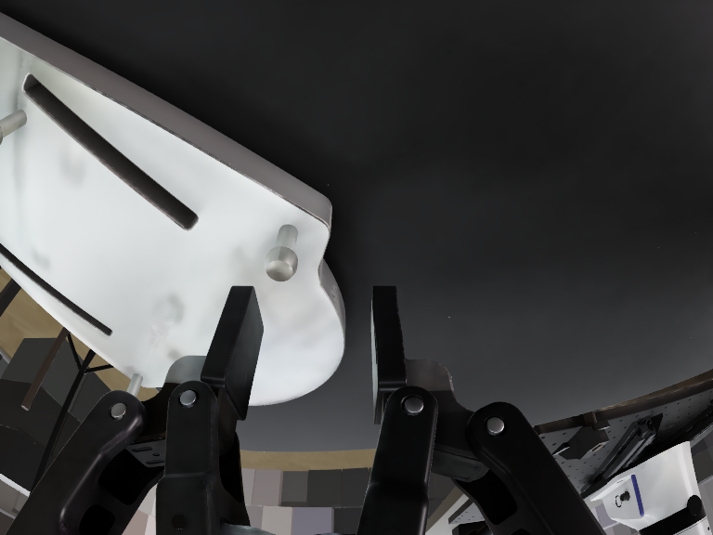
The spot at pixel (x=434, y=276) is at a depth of 7.2 inches.
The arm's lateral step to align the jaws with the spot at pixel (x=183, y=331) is 3.1 inches to the left.
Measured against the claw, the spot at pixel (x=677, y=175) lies right.
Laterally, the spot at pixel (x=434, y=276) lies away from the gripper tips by 2.1 inches to the right.
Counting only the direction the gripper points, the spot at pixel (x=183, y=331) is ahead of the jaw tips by 1.3 inches.
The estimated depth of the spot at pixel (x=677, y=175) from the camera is 5.6 inches.
